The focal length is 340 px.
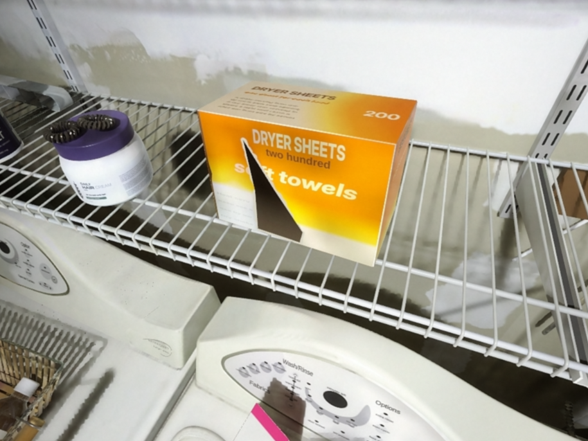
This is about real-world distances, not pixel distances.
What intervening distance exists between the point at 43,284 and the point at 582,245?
3.221 ft

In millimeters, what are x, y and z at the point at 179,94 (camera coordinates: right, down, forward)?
(-218, -241, 648)

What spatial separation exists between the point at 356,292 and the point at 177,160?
21.61 inches

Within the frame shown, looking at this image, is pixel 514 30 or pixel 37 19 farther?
pixel 37 19

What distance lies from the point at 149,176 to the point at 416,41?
39.3 centimetres

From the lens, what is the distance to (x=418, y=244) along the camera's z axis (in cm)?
69.8

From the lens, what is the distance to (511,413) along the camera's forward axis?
1.469ft

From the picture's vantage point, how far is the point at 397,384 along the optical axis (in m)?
0.414

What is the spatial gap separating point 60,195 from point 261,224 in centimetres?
105.0

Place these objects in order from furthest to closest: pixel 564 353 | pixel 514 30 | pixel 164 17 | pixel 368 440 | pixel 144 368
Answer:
pixel 144 368
pixel 164 17
pixel 368 440
pixel 514 30
pixel 564 353

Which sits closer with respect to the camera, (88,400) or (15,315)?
(88,400)

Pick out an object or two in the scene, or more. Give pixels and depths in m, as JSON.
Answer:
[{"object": "orange box", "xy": [285, 174], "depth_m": 0.302}, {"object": "white jar", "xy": [135, 166], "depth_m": 0.418}, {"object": "brown wire basket", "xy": [32, 428], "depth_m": 0.411}]

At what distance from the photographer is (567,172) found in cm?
47.8

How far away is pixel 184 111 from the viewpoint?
2.211ft

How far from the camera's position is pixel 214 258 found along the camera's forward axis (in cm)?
36.5

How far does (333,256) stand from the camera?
35.5 centimetres

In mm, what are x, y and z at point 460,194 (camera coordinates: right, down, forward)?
(284, -44, 583)

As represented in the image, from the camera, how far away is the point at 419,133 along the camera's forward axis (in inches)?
21.00
